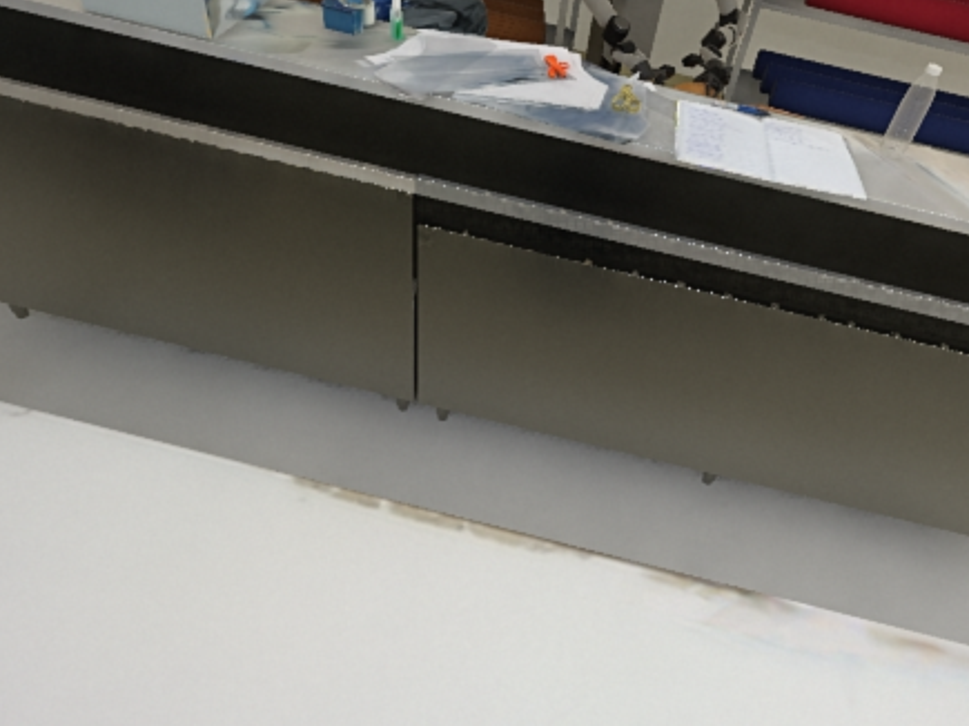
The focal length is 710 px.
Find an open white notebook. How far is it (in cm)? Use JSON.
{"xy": [713, 132], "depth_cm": 162.6}
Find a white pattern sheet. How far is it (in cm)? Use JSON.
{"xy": [586, 90], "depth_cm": 167.9}
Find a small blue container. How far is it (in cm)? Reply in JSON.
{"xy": [344, 7], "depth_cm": 168.0}
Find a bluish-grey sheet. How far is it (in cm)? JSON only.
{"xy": [575, 121], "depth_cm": 157.1}
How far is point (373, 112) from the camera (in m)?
1.634
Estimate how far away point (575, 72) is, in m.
1.738
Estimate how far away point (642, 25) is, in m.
2.460
